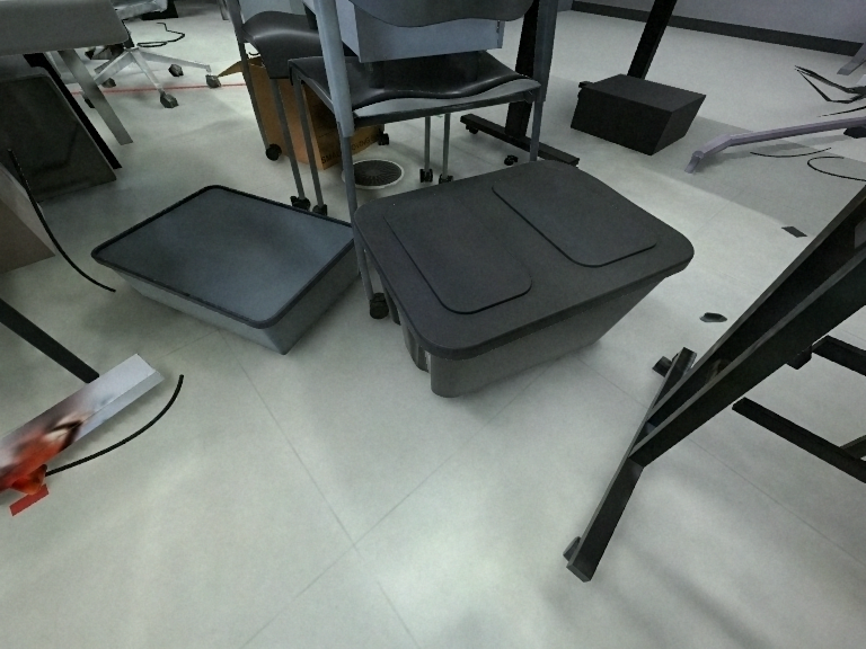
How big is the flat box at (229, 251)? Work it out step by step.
Physical span ≈ 55.0 cm
Edge pixels: (149, 217), (336, 298)
Span in pixels = √((336 − 149)² + (298 − 217)²) = 204 px
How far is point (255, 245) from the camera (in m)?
0.86
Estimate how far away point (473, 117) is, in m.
1.60
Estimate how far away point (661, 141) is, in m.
1.54
